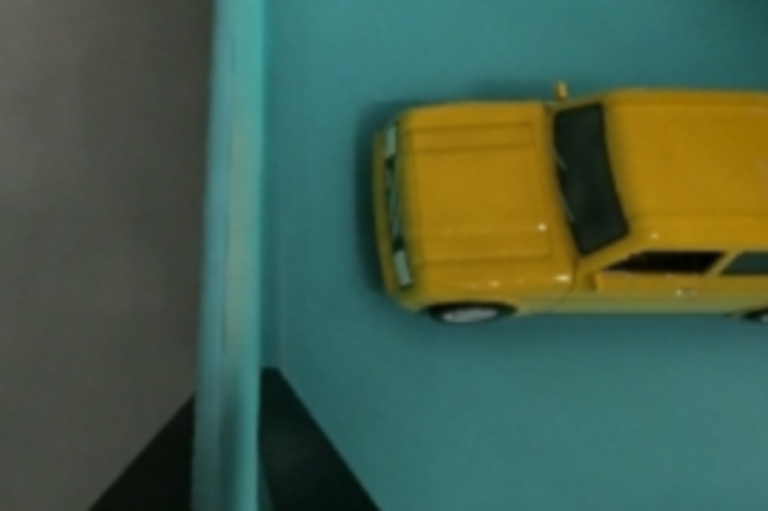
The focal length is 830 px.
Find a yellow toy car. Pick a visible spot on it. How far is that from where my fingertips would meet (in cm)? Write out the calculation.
Where the fingertips would meet: at (229, 413), depth ≈ 9.2 cm
Yellow toy car: at (535, 184), depth ≈ 16.5 cm
Ahead = object depth - fingertip depth = 16.5 - 9.2 = 7.3 cm
Right of the fingertips ≈ 5.6 cm
Down from the fingertips ≈ -2.2 cm
Total distance = sqrt(ahead^2 + right^2 + down^2) = sqrt(7.3^2 + 5.6^2 + (-2.2)^2) = 9.5 cm
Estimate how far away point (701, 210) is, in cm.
15.1
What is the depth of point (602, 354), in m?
0.178
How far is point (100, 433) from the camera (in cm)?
19.9
